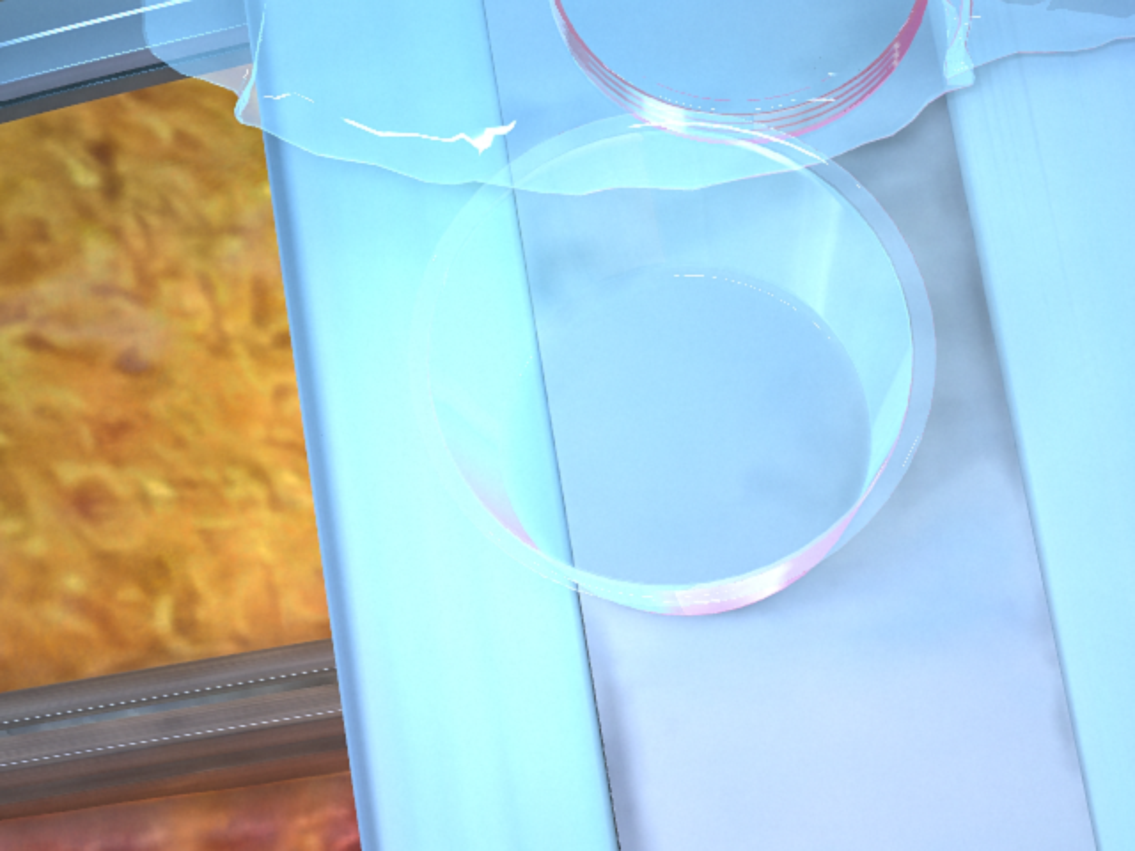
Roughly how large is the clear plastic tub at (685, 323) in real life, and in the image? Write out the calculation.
Actual span ≈ 14.3 cm
Edge pixels: (489, 539), (852, 176)
Span in pixels = √((852 - 489)² + (539 - 176)²) = 513 px
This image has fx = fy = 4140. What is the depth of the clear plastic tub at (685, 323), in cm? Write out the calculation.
Depth = focal length · actual span / span in pixels = 4140 · 14.3 / 513 = 115.4 cm
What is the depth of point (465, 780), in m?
1.172
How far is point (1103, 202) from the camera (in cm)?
122.0
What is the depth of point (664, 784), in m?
1.167
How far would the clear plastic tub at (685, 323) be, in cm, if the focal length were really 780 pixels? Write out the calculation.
Depth = focal length · actual span / span in pixels = 780 · 14.3 / 513 = 21.7 cm
